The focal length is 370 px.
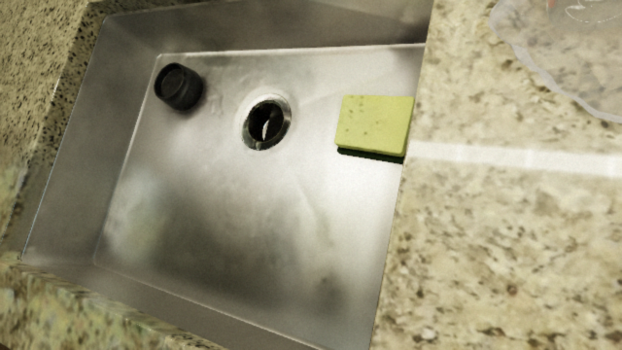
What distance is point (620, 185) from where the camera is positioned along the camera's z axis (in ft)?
0.75

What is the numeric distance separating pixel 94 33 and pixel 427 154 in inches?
21.62

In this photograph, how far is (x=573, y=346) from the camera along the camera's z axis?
21.9cm

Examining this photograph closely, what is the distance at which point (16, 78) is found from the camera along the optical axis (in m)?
0.59

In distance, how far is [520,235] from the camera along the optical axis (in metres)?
0.24

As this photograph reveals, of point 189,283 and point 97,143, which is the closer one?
point 189,283

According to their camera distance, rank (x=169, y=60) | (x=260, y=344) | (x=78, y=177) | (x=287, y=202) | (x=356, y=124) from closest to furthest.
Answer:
(x=260, y=344), (x=356, y=124), (x=287, y=202), (x=78, y=177), (x=169, y=60)

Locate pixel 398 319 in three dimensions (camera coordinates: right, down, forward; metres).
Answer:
(0.062, 0.102, 0.263)

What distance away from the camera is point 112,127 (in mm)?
616

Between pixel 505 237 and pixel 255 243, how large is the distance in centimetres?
32.2

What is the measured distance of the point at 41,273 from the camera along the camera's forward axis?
46.9 centimetres

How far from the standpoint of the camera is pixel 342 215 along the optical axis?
45.0 cm

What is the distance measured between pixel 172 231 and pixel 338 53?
0.35 meters

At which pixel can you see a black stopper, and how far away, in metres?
(167,83), 0.600 metres

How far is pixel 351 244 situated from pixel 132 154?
0.42 m

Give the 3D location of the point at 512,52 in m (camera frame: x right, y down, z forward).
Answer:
(0.149, -0.090, 0.275)

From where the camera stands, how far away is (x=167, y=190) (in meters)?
0.58

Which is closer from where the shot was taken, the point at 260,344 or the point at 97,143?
the point at 260,344
